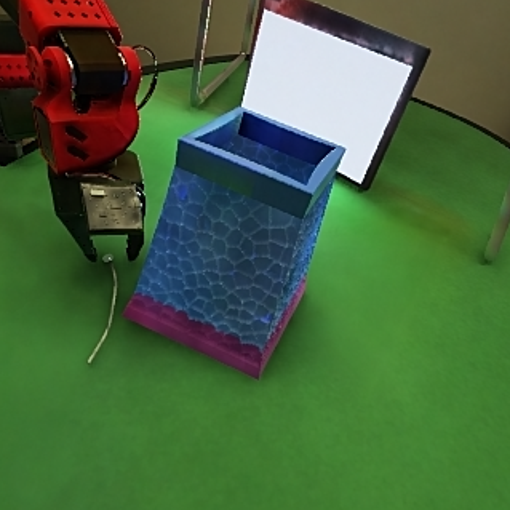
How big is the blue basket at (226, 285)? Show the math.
True span ~ 18.9 cm
Edge pixels: (197, 351), (271, 119)
Apparent span = sqrt((271 - 197)**2 + (351 - 119)**2) = 244 px
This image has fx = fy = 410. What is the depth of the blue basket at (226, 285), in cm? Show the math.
Depth = focal length * true span / apparent span = 410 * 18.9 / 244 = 31.8 cm
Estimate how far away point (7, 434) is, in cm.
25.1
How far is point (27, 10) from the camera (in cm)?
24.0
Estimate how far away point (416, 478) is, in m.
0.29
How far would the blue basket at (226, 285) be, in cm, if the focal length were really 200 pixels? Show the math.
Depth = focal length * true span / apparent span = 200 * 18.9 / 244 = 15.5 cm
